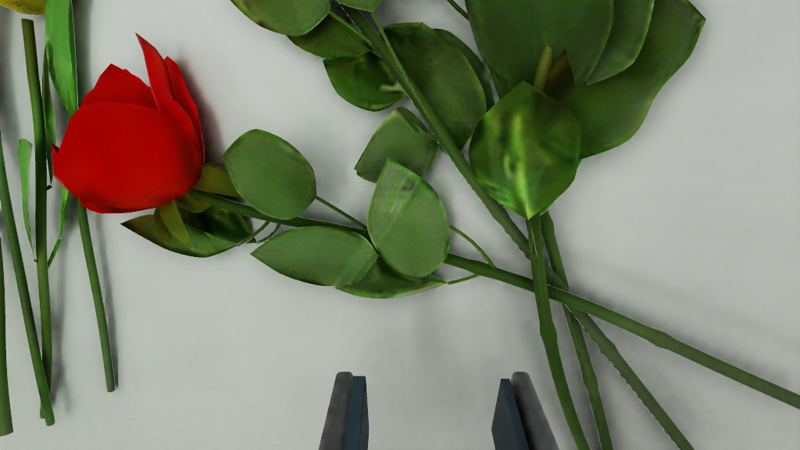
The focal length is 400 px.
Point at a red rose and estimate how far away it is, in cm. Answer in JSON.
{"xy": [125, 159], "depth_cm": 16.6}
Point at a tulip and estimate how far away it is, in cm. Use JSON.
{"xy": [21, 291], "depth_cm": 22.2}
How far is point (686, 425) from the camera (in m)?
0.182
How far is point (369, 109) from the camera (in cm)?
17.8
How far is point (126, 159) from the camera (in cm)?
16.6
